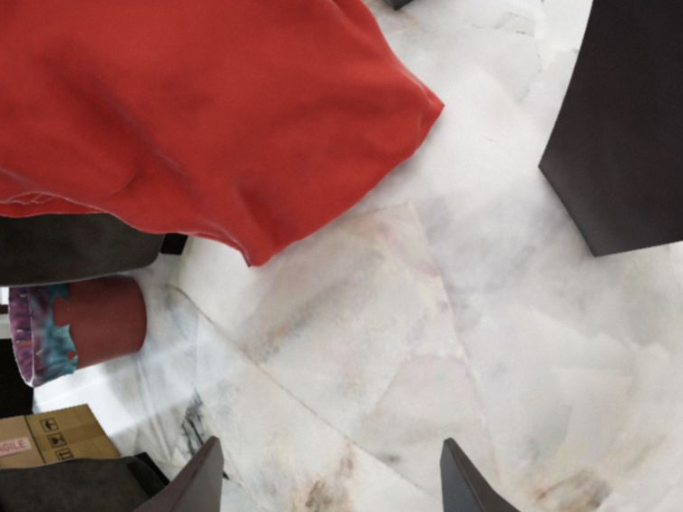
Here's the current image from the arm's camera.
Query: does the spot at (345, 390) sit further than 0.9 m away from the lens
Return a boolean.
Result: false
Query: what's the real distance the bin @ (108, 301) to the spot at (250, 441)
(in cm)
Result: 41.5 cm
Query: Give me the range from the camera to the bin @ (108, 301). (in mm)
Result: 599 mm
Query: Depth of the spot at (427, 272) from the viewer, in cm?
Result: 44.2 cm
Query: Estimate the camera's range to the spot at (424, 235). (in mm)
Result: 446 mm
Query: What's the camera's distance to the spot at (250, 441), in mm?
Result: 552 mm
